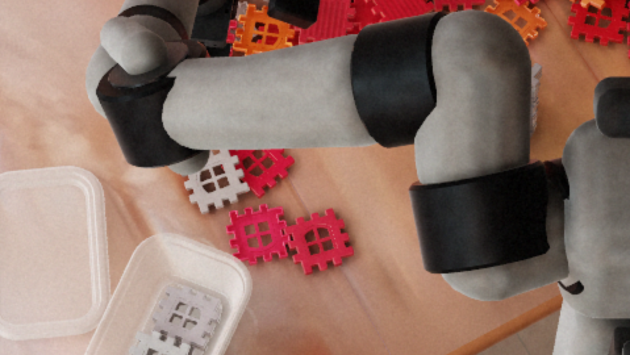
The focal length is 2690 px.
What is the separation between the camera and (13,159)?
97.30 inches

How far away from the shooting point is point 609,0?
252.0cm

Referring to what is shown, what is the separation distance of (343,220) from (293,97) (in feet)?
1.893

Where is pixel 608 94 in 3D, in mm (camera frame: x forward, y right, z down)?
(1692, 185, -53)

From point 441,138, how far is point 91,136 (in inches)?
28.24

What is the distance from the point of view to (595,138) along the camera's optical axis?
183.6cm

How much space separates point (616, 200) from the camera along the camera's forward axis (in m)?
1.816

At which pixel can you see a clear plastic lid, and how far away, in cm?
[57,222], 244.6 cm

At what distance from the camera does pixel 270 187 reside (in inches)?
96.53

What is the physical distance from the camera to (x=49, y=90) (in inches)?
98.40

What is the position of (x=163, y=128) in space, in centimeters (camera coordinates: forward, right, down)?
(195.6, -11.0, -3.6)

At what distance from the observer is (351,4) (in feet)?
8.261

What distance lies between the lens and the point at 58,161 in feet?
8.105
